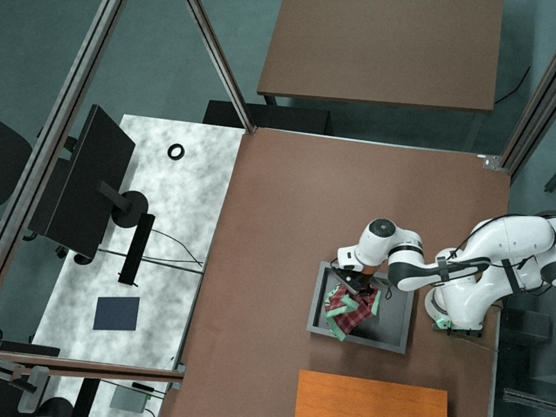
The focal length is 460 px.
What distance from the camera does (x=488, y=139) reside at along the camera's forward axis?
9.419 feet

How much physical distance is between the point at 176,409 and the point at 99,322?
0.539 m

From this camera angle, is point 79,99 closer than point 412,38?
Yes

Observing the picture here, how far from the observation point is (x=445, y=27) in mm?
2318

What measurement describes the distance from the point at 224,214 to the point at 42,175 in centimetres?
119.9

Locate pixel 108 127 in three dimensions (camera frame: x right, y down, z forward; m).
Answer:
(-0.755, -0.361, 2.032)

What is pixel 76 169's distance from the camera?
1.872 m

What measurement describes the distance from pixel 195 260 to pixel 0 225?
3.902ft

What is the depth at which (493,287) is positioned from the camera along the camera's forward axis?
1.412 m

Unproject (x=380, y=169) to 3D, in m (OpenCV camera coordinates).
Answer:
(0.458, -0.177, 2.109)

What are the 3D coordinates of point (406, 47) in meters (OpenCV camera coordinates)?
(0.630, -0.793, 2.318)

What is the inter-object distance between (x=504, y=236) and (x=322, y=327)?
88.9 cm

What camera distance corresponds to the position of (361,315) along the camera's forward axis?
1734 mm

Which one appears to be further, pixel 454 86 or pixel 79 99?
pixel 454 86

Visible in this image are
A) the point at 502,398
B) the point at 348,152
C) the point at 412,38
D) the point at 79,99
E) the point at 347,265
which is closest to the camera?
the point at 79,99

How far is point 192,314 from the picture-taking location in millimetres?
2813

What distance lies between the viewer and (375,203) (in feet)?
6.739

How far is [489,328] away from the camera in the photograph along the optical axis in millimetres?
1793

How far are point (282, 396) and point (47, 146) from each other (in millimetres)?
1319

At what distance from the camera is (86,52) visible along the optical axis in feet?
3.583

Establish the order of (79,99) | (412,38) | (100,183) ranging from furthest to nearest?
(412,38)
(100,183)
(79,99)

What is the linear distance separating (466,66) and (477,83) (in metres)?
0.102

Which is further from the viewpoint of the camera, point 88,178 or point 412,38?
point 412,38
